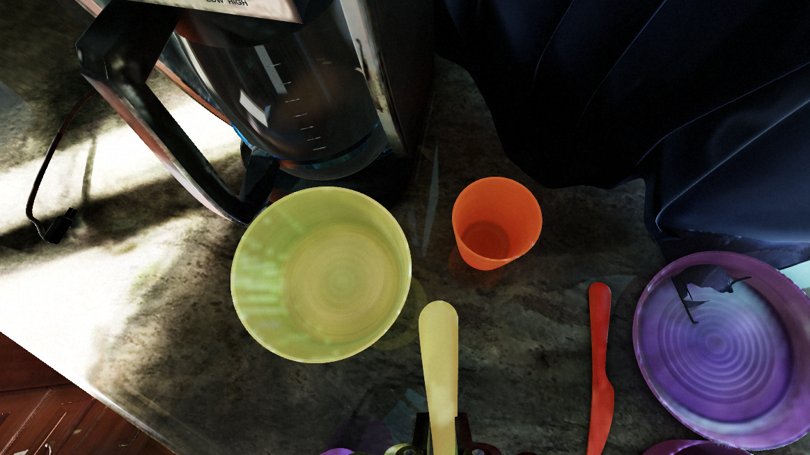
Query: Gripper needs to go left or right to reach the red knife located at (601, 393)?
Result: Right.
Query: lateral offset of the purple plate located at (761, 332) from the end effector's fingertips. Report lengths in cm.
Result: Right 32.9 centimetres.
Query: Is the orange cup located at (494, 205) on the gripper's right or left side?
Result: Right.
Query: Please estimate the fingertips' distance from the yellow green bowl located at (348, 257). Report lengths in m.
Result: 0.151 metres.
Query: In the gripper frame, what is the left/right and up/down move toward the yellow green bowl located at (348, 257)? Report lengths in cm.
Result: Left 7.6 centimetres / up 9.8 centimetres.
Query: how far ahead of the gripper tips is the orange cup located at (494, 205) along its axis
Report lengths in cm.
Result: 14.3 centimetres.
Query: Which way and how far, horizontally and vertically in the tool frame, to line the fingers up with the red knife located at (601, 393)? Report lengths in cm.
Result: Right 15.9 centimetres / down 3.4 centimetres.
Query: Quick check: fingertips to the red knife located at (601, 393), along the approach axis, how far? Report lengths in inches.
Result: 5.4 inches.
